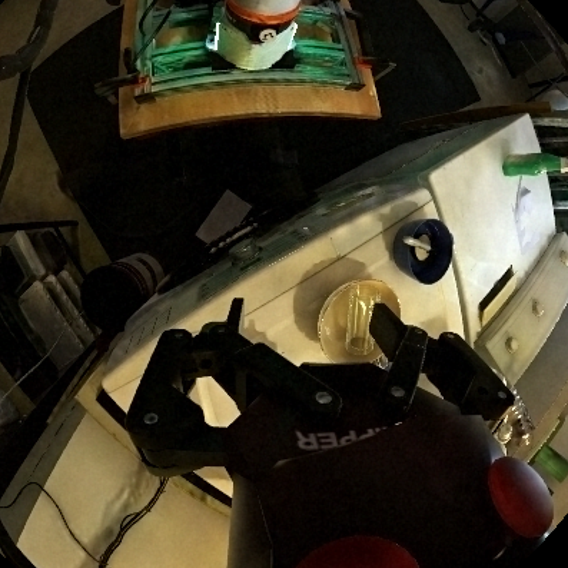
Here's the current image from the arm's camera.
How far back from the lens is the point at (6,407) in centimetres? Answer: 34cm.
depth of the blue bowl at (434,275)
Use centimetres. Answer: 41cm.
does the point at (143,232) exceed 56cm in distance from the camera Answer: Yes.
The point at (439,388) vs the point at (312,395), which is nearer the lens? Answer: The point at (312,395).
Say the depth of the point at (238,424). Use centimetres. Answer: 7cm.
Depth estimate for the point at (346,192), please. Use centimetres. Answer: 57cm.
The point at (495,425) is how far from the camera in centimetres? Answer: 7cm.
